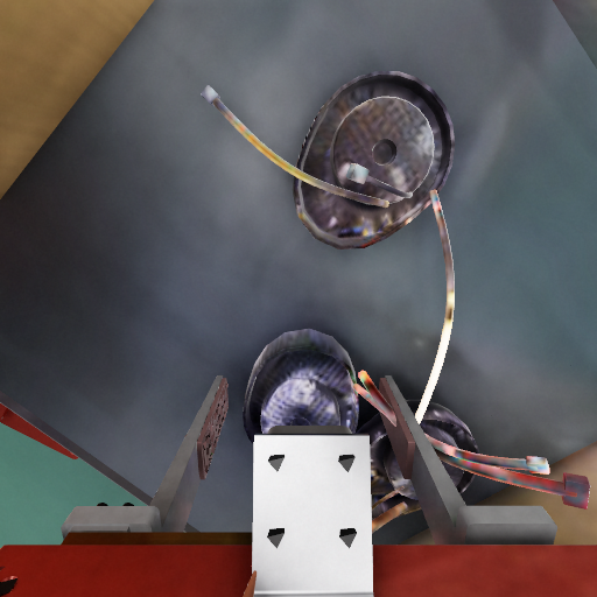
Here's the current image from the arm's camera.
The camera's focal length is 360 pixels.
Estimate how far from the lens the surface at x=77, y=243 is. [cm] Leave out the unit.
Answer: 20.9
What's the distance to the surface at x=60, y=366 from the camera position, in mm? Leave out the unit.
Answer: 233
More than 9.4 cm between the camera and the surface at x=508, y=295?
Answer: Yep
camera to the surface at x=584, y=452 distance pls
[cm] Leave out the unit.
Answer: 24.7
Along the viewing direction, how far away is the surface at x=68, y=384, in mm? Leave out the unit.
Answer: 236
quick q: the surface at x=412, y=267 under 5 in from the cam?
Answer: Nope
